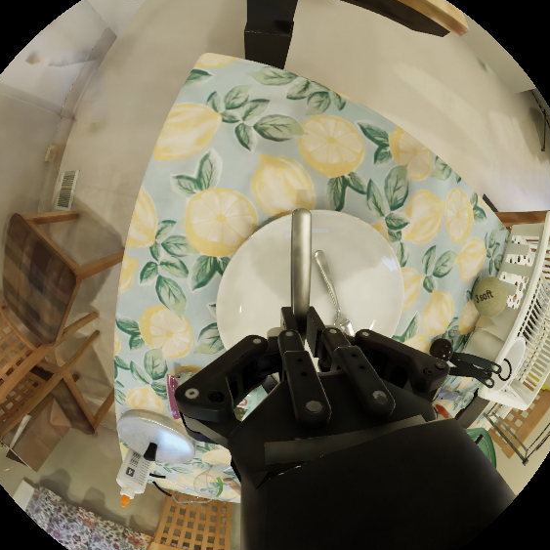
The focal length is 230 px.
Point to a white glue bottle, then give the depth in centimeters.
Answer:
(132, 475), 25.2 centimeters

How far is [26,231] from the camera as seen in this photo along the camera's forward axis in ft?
1.490

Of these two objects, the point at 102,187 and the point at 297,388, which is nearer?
the point at 297,388

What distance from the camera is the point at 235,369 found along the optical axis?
0.315 ft

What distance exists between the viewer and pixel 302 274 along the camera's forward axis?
6.10 inches

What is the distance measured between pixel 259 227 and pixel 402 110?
4.078 ft

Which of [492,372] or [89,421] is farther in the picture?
[89,421]

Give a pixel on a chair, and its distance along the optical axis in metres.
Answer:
(27, 252), 0.459 metres

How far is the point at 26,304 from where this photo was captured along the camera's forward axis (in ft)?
1.626

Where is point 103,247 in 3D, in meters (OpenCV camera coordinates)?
(-0.845, -0.140, 0.908)

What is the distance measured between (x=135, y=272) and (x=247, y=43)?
1.693 ft

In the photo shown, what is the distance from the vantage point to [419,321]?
0.979 feet

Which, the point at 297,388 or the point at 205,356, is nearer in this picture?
the point at 297,388

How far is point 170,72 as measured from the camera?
2.353ft

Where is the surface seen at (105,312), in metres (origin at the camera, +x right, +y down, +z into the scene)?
(-0.908, 0.197, 0.993)

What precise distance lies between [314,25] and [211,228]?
139.2 centimetres

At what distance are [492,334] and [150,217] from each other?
0.553 meters

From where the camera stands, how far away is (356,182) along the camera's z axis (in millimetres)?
238

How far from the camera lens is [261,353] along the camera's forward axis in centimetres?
11.1

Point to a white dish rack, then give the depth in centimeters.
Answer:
(489,345), 25.9 centimeters
